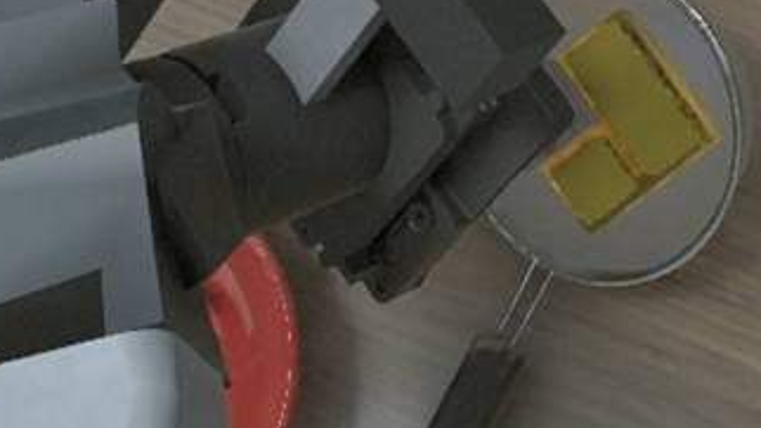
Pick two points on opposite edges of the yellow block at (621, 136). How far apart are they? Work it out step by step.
Real size: about 6.5 cm
Edges: (560, 55), (659, 187)
Size in the image = sqrt((659 - 560)^2 + (187 - 55)^2) = 165 px
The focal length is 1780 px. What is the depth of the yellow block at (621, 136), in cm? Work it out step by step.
Distance from the camera = focal length * real size / size in the image = 1780 * 6.5 / 165 = 70.1 cm
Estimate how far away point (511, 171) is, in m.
0.52
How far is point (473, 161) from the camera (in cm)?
53.3
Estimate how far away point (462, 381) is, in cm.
68.9
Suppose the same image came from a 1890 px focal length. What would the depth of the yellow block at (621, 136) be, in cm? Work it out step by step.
Distance from the camera = focal length * real size / size in the image = 1890 * 6.5 / 165 = 74.5 cm
